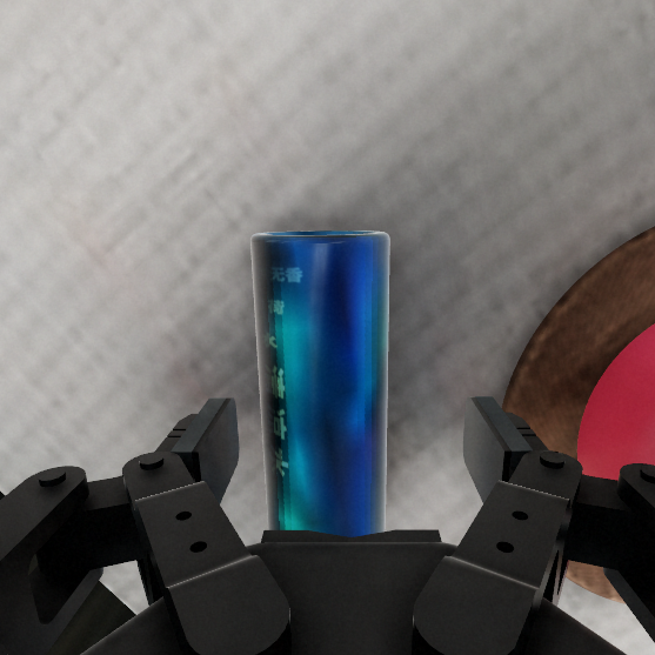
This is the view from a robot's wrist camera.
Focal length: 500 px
the surface at <602, 408> less than 7 in from the end effector fingertips
Options: No | Yes

Yes

Report the distance the surface at <553, 336> lies ahead of the fingertips along the gripper's heading. Answer in inches.

0.9 in

Compared with the jaws, is the surface at <553, 336> on the left or the right?
Options: left | right

right

Left/right offset of the surface at <543, 319> with respect to the end effector?
Options: 2.6 in right | 2.6 in left

2.6 in right

Determine the vertical component, in the gripper camera image, of the surface at <553, 336>'s offset from the gripper's pointing line.
Options: 0.9 in down | 0.9 in up

0.9 in up

What forward distance along the tool axis separates the fingertips from the surface at <543, 319>?
Options: 0.5 in | 1.0 in

1.0 in

